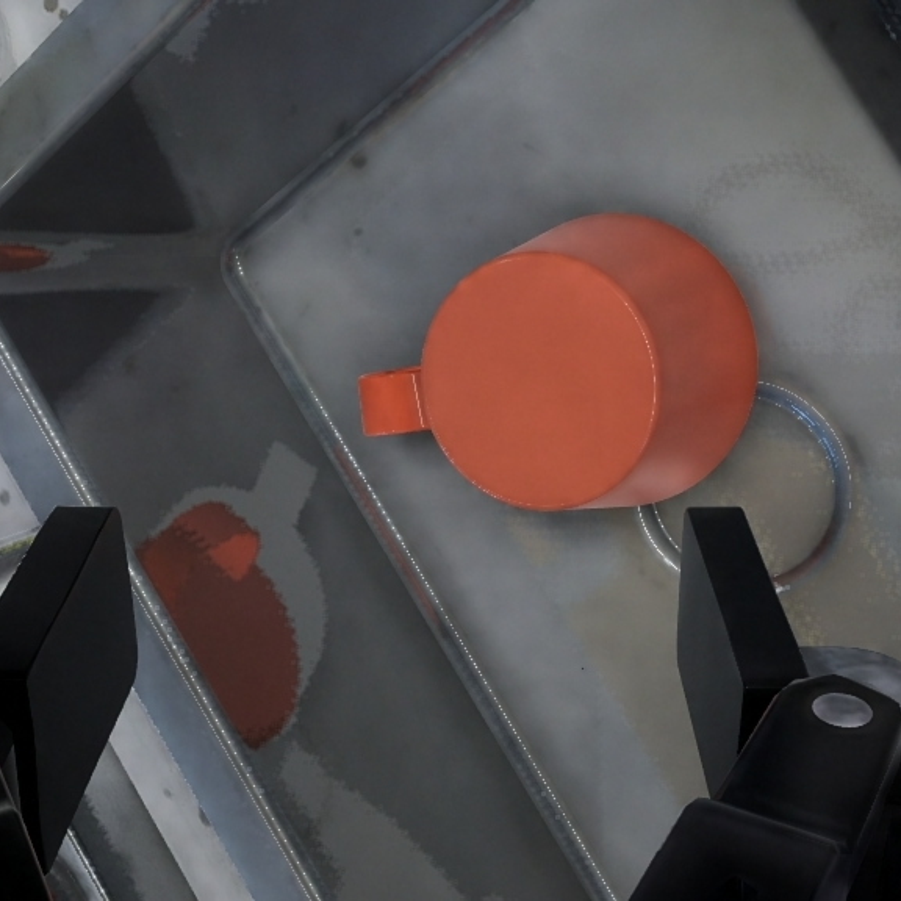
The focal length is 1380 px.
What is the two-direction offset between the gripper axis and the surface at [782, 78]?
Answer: 6.4 cm to the right, 3.3 cm up
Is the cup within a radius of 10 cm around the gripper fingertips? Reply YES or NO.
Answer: YES
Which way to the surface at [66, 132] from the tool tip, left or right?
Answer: left
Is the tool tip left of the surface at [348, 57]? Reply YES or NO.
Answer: NO
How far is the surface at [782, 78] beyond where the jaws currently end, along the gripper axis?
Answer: 11.1 cm
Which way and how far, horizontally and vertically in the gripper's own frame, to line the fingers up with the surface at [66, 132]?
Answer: 6.2 cm to the left, 2.8 cm up
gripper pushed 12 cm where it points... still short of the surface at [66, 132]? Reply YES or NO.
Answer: NO
